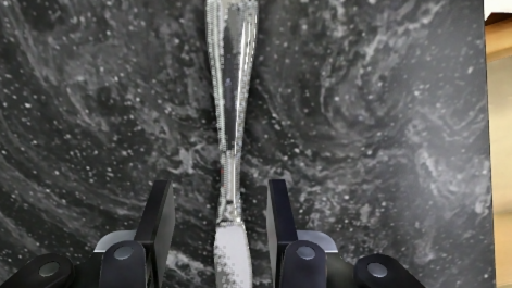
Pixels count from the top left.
How far ahead of your fingertips is the point at column 422, row 113, counting only the way the gripper faces, in cm? Answer in JSON.
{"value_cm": 3.0}
How far left or right, up or down, and forward or back must the fingertips move to reach the silver knife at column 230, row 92, in cm? Answer in JSON. Positive means right and down and forward.
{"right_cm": 0.4, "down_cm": -3.9, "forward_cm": 2.0}
vertical distance from gripper axis to the point at column 462, row 89 (end-effector frame), in cm? Answer in JSON. Positive means down.
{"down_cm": -3.7}
